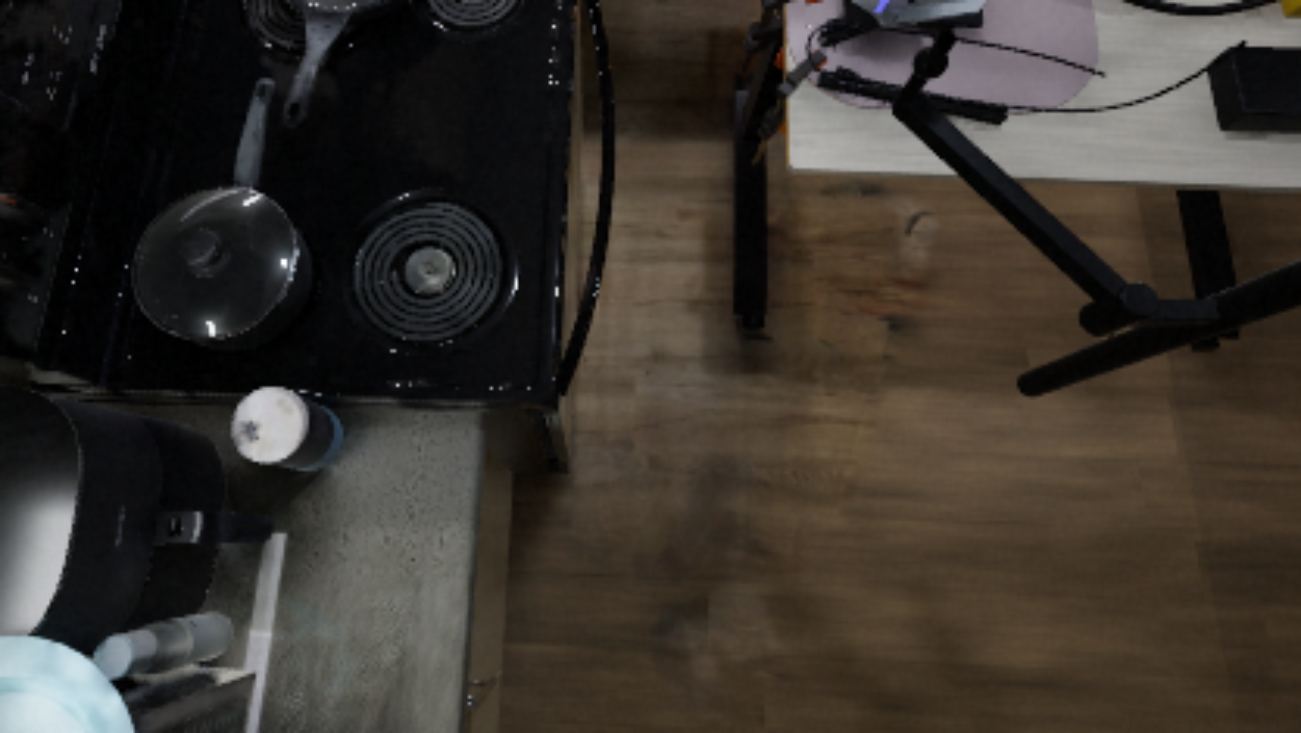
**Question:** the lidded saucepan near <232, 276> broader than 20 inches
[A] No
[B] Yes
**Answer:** [A] No

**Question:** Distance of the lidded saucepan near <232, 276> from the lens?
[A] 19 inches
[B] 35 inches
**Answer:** [B] 35 inches

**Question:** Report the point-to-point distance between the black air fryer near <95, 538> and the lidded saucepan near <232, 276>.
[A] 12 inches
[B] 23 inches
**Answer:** [A] 12 inches

